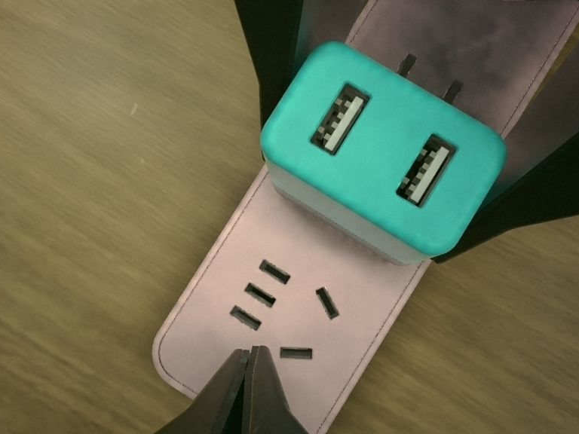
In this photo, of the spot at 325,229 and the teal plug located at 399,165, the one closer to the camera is the teal plug located at 399,165.
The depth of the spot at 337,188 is thirteen centimetres.
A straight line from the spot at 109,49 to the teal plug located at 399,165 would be eleven centimetres long.
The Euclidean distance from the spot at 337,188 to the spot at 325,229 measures five centimetres.
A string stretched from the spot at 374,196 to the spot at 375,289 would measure five centimetres.
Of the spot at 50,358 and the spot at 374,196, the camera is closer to the spot at 374,196.
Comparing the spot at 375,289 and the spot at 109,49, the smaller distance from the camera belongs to the spot at 375,289.
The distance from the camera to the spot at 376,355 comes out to nineteen centimetres.
